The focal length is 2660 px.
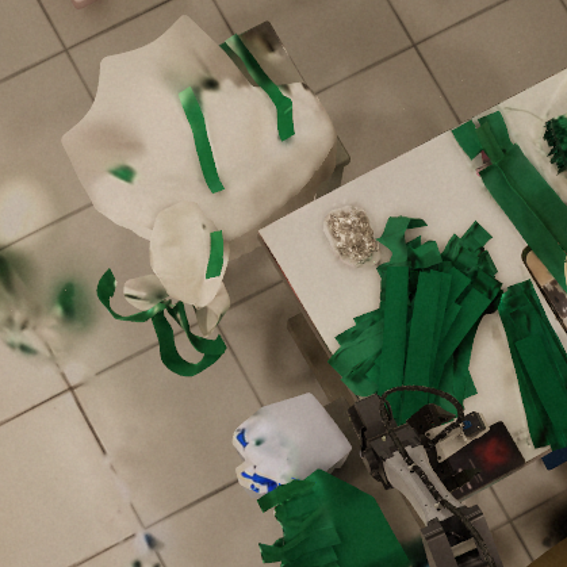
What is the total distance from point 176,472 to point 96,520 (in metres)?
0.173

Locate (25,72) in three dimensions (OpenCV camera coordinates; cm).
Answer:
(-50.3, -41.1, 518.5)

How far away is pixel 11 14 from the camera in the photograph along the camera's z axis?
5.219m

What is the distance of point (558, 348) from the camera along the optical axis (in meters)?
4.279

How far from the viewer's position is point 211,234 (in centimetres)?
446.4

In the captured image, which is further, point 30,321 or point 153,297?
point 30,321

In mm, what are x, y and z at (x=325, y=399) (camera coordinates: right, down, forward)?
(79, 220, 5018)

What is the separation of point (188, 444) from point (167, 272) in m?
0.616

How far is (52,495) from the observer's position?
16.217 feet

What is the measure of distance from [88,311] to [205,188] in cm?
64.2

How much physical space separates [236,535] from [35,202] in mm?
755

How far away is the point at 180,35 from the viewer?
182.75 inches

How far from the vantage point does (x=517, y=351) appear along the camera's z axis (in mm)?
4281

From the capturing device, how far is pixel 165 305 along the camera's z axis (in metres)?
4.521

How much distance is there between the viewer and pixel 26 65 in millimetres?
5189

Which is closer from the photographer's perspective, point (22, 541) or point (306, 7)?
point (22, 541)

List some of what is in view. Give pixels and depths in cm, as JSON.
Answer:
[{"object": "white fabric bag", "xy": [184, 154], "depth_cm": 451.2}]

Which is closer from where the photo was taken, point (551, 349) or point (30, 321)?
point (551, 349)
